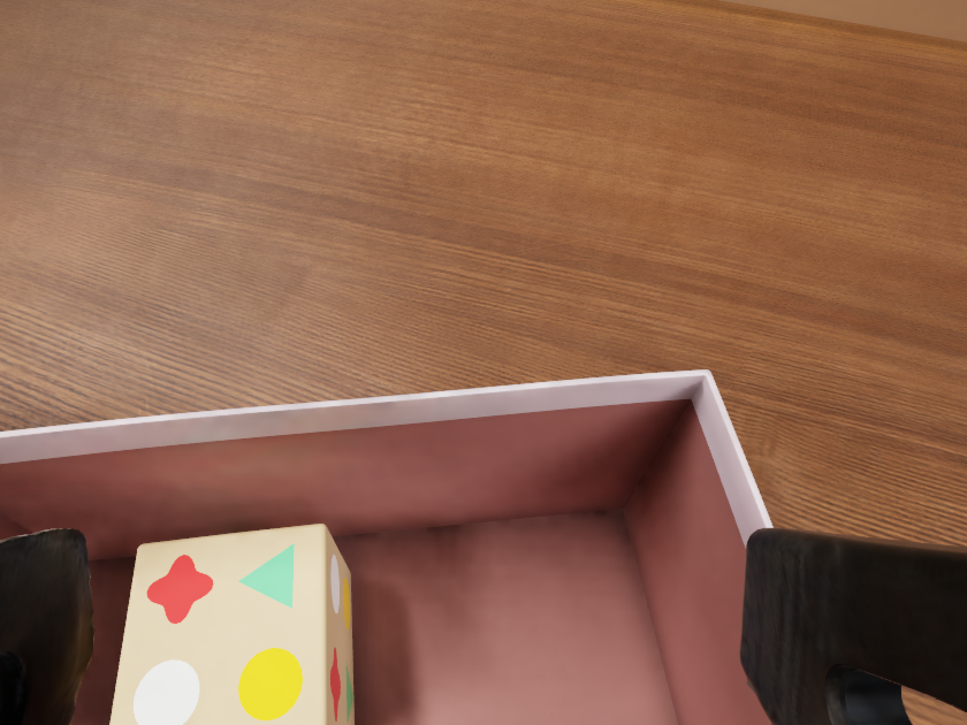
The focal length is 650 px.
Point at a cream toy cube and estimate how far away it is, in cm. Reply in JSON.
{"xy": [256, 678], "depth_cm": 15.1}
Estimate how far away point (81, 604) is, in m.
0.066
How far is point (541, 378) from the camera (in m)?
0.256
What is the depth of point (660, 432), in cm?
17.3
